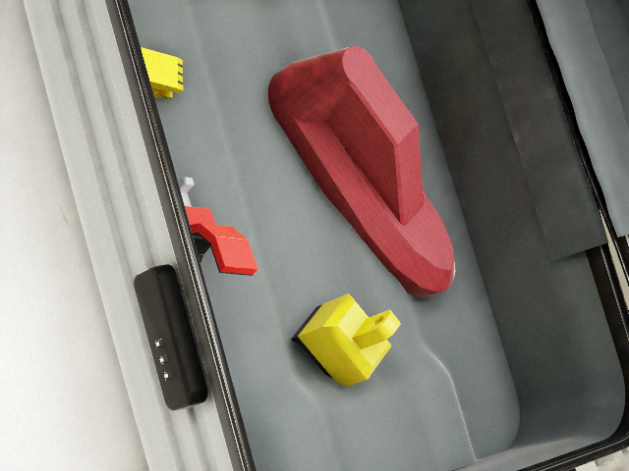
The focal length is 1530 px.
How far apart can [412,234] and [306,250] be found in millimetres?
78

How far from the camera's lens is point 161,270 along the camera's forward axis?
83.7 centimetres

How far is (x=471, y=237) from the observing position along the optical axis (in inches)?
43.99

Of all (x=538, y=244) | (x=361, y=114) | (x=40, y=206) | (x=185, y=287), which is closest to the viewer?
(x=185, y=287)

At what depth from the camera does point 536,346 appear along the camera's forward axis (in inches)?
42.73

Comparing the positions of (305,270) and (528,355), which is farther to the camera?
(528,355)

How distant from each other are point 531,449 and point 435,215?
0.175 m

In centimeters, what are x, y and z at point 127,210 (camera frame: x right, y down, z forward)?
(-10.7, -1.4, 87.4)

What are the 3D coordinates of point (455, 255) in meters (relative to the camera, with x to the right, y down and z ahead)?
(0.103, 0.015, 1.114)

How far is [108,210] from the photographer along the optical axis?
0.885 meters

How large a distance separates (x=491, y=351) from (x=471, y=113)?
173mm

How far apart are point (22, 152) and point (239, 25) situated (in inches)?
7.76

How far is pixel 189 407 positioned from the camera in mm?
844

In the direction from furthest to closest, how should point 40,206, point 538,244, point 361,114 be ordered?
1. point 538,244
2. point 361,114
3. point 40,206

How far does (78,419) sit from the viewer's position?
0.894 metres

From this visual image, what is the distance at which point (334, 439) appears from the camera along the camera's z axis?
968 mm

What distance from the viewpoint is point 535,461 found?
3.188 feet

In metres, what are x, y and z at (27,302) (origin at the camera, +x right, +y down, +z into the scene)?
(-0.168, 0.039, 0.896)

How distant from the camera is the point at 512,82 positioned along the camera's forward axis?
107.7 centimetres

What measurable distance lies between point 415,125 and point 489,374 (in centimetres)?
19.9

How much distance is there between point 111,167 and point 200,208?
7.6 cm

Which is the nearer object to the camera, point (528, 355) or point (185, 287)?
point (185, 287)

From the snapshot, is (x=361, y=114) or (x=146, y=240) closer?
(x=146, y=240)
